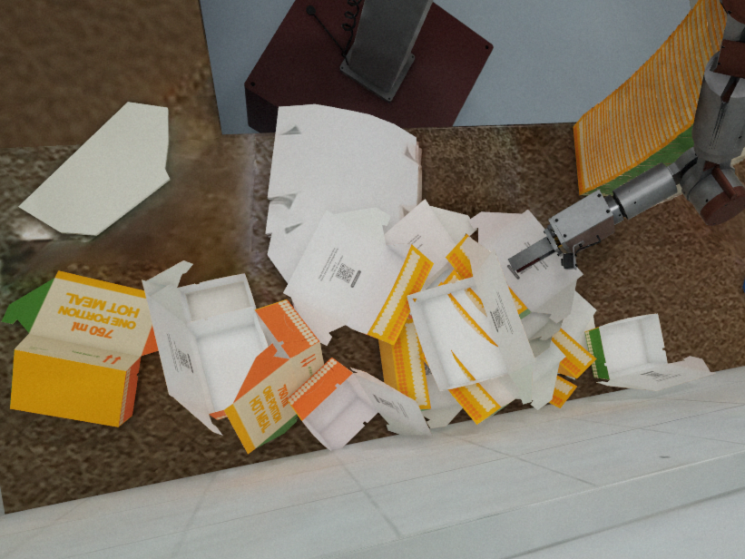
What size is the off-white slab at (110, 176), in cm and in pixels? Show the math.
Actual size: about 27.0 cm
Endpoints: (56, 229), (168, 121)
Size in pixels = sqrt((168 - 56)^2 + (229 - 121)^2) = 156 px
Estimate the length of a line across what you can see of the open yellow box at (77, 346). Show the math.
Actual size: about 24.3 cm
Endpoints: (65, 418), (89, 277)
Size in pixels = sqrt((89 - 65)^2 + (418 - 277)^2) = 143 px
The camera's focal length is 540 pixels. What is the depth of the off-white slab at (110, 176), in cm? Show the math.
Distance = focal length * actual size / size in pixels = 540 * 27.0 / 156 = 93.5 cm
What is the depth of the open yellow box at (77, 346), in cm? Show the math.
Distance = focal length * actual size / size in pixels = 540 * 24.3 / 143 = 91.8 cm
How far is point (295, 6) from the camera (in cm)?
160.1
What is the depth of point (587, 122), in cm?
116.4
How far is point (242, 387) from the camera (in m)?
0.79
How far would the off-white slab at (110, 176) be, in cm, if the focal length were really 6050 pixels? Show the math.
Distance = focal length * actual size / size in pixels = 6050 * 27.0 / 156 = 1047.1 cm
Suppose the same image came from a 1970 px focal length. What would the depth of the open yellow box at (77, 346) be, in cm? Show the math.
Distance = focal length * actual size / size in pixels = 1970 * 24.3 / 143 = 334.8 cm
